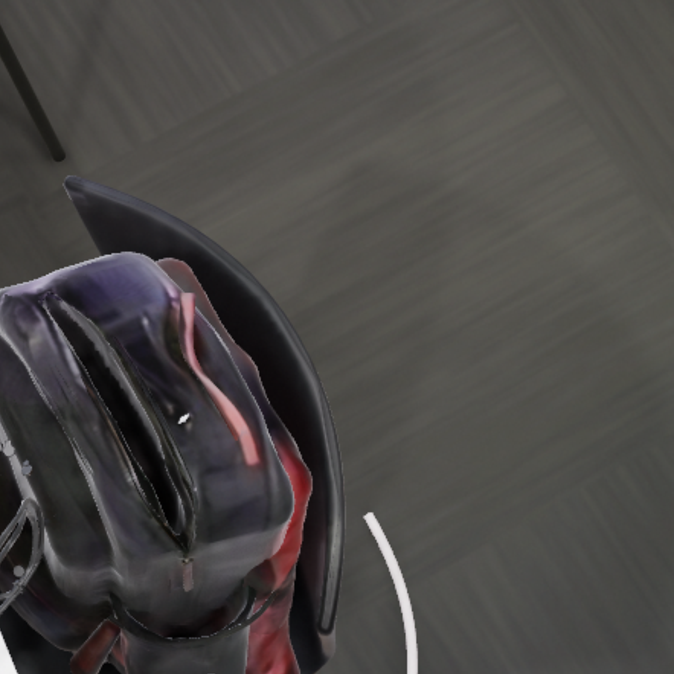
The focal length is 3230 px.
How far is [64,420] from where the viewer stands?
2670mm

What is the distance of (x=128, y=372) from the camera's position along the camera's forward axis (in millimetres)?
2663

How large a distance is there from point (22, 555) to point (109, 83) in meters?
1.044

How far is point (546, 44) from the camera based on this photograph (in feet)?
12.476

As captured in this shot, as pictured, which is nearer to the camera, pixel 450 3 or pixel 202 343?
pixel 202 343

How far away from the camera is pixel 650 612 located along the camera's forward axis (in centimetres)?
357.0

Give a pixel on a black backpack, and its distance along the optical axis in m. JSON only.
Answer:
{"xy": [128, 453], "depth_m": 2.647}

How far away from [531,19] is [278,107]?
322 mm

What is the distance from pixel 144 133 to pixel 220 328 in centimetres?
98.1

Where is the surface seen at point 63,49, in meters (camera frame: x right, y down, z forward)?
(-0.319, -0.335, 3.763)

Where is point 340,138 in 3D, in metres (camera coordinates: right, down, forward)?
(0.004, -0.230, 3.746)

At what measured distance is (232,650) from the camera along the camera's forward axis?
285.3 centimetres

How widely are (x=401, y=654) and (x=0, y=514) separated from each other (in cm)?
81.4

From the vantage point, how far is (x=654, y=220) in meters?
3.734

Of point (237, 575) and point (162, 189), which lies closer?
point (237, 575)

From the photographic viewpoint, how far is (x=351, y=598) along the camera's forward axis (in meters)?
3.555

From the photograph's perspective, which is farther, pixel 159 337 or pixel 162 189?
pixel 162 189

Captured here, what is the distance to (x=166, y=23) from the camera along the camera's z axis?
3783 mm
